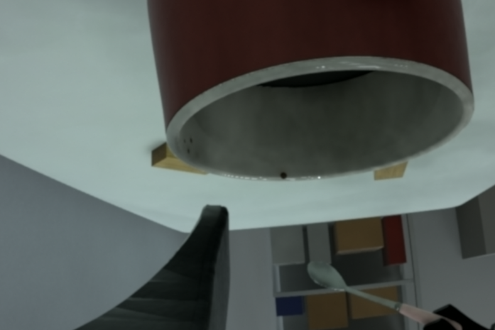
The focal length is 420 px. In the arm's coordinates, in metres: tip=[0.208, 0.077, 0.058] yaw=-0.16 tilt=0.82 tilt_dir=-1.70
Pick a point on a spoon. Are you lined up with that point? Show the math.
Spoon: pixel (320, 271)
Spot straight below the gripper: (366, 66)
Error right in the picture ≈ 0.024 m (measured in the arm's xy plane; from this camera angle, the point appears left of the landing spot)
Error up in the picture ≈ -0.254 m
Picture right, in the arm's axes = (cos(yaw), sin(yaw)) = (cos(-0.16), sin(-0.16)) = (0.987, -0.159)
Picture up, in the arm's axes = (-sin(yaw), cos(yaw)) = (0.159, 0.987)
Move = error right × picture right + error up × picture up = 0.024 × (0.987, -0.159) + (-0.254) × (0.159, 0.987) = (-0.017, -0.255) m
Target = tip + move = (0.208, 0.077) + (-0.017, -0.255) = (0.191, -0.178) m
Length of the move = √((-0.017)² + (-0.255)²) = 0.256 m
Lined up (within 0.02 m)? 0.256 ≥ 0.02, so no
